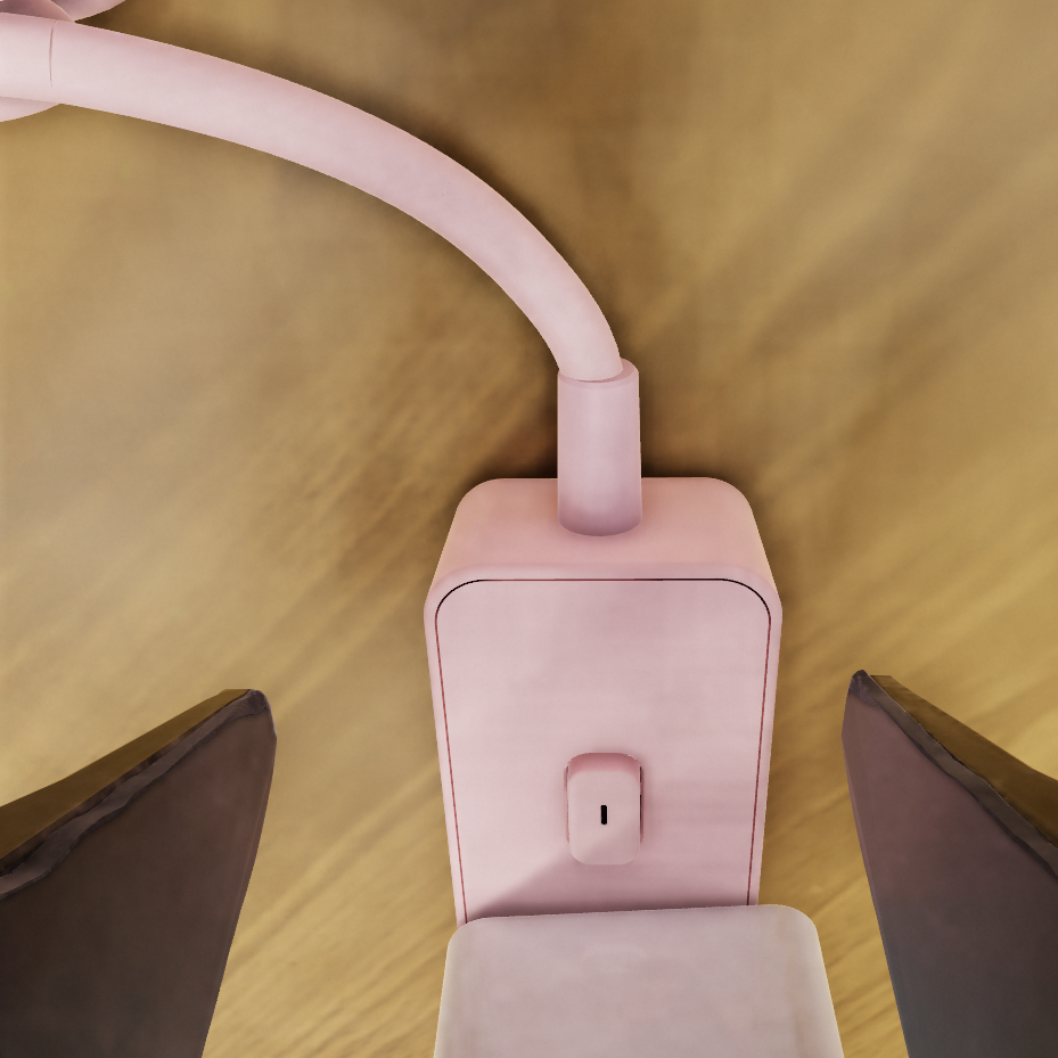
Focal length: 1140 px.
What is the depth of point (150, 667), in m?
0.18
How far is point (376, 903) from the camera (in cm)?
20.6
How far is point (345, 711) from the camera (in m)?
0.18
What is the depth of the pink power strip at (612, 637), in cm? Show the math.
Physical size ≈ 4.4 cm
Edges: (427, 652), (781, 624)
Size in pixels = √((781 − 427)² + (652 − 624)²) = 355 px
Distance from the camera = focal length × physical size ÷ size in pixels = 1140 × 4.4 ÷ 355 = 14.1 cm
